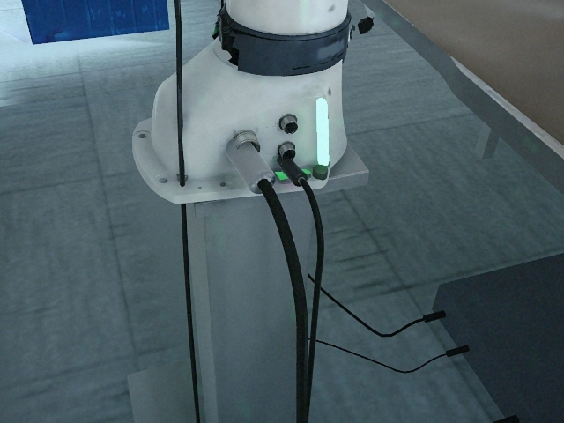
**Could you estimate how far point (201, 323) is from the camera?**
Roughly 820 millimetres

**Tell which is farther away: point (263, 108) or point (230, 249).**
Point (230, 249)

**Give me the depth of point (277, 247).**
Roughly 666 millimetres

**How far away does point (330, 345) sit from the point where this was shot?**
Roughly 1225 millimetres

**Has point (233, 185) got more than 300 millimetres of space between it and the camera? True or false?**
True

